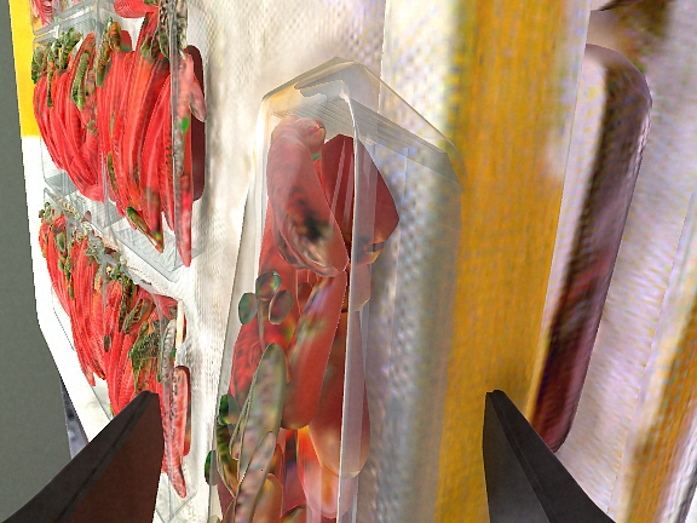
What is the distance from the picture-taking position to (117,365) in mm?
322

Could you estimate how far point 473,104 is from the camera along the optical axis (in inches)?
3.74

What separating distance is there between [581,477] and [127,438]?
0.503ft

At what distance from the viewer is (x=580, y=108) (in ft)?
0.408

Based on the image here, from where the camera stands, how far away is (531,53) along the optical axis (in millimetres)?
100

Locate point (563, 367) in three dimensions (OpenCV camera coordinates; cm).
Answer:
(5.9, 2.9, 15.8)

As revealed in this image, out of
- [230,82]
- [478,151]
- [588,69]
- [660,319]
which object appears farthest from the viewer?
[230,82]

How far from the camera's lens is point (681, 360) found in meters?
0.156

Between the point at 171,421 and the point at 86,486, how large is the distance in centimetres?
21.6

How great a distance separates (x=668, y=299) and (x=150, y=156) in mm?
199

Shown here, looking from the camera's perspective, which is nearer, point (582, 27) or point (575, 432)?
point (582, 27)

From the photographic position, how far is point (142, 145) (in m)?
0.249

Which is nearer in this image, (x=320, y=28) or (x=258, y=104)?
(x=320, y=28)

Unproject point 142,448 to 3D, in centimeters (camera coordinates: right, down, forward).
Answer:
(-3.2, 2.9, 9.1)

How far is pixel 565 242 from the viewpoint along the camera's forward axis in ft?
0.450

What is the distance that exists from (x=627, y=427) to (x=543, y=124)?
4.22 inches

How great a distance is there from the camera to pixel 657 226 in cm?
15.2
